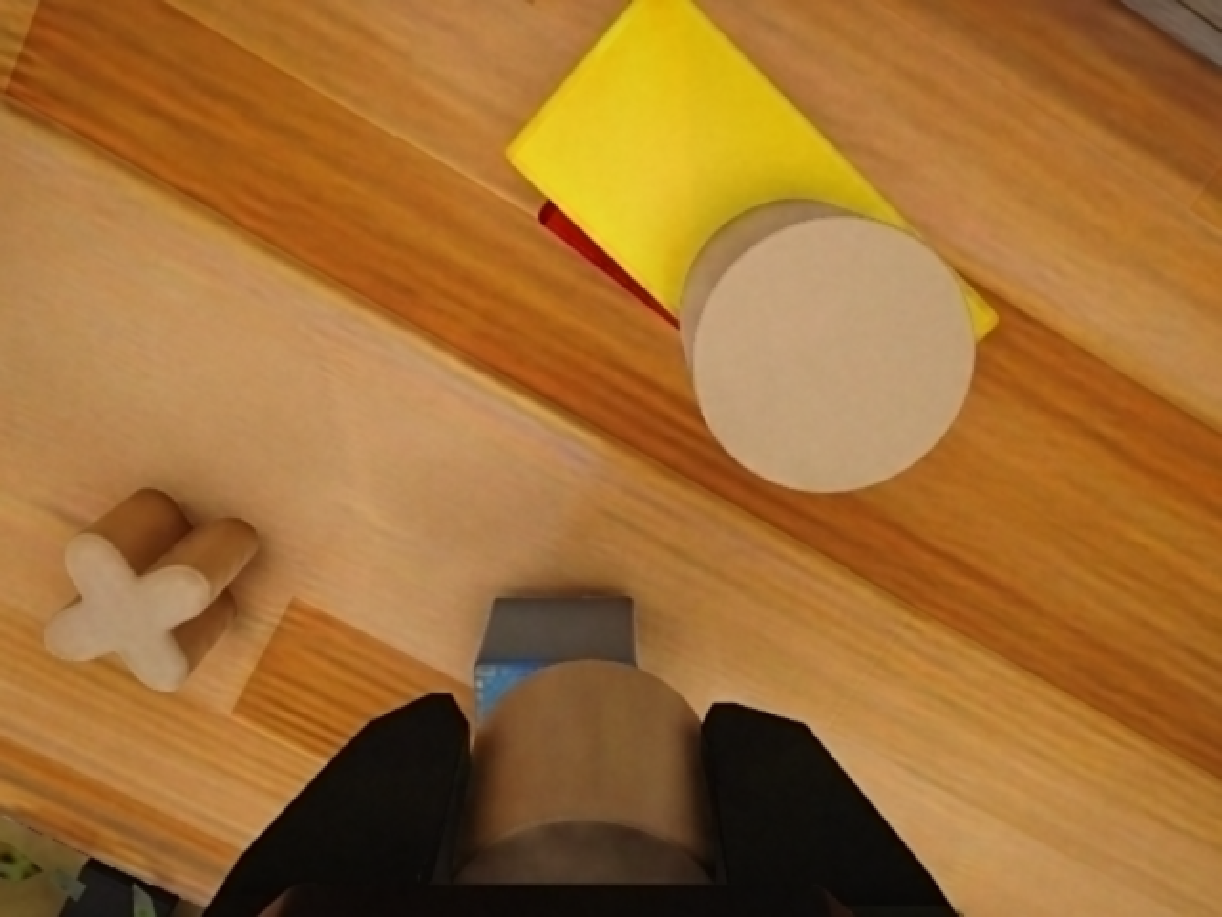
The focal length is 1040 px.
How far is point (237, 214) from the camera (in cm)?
18.8
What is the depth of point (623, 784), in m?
0.098
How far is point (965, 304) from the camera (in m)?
0.102
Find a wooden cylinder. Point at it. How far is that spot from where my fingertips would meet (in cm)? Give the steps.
Where the fingertips would meet: pixel (589, 784), depth ~ 12.0 cm
Wooden cylinder: pixel (831, 377), depth ~ 10.5 cm
Forward = object depth - fingertip depth = 10.5 - 12.0 = -1.5 cm
Right of the fingertips ~ 2.5 cm
Down from the fingertips ~ -4.6 cm
Total distance = sqrt(forward**2 + right**2 + down**2) = sqrt((-1.5)**2 + 2.5**2 + (-4.6)**2) = 5.4 cm
